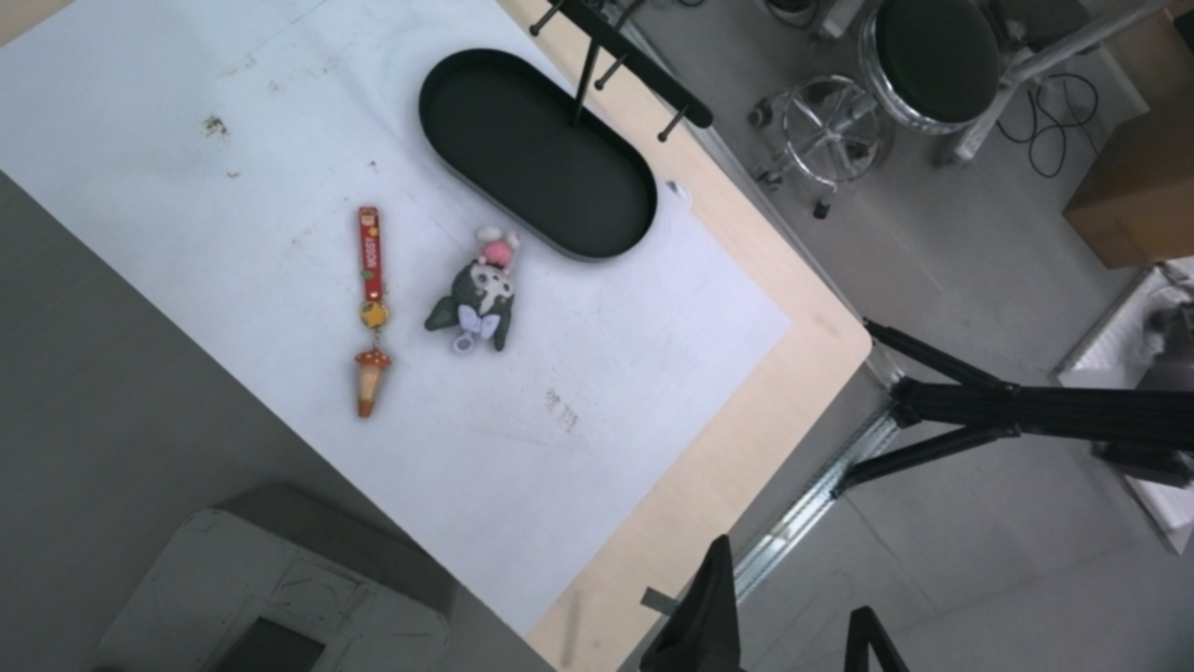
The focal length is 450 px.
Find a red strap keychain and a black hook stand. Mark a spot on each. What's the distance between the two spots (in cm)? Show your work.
Red strap keychain: at (371, 367), depth ≈ 46.3 cm
Black hook stand: at (532, 140), depth ≈ 54.0 cm
Offset in the image plane ≈ 30.7 cm
Depth offset = 54.0 − 46.3 = 7.7 cm
Total distance = √(offset in the image plane² + depth offset²) = √(30.7² + 7.7²) = 31.7 cm
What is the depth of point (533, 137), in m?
0.54
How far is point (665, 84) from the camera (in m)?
0.37
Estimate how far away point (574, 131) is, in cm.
55.2
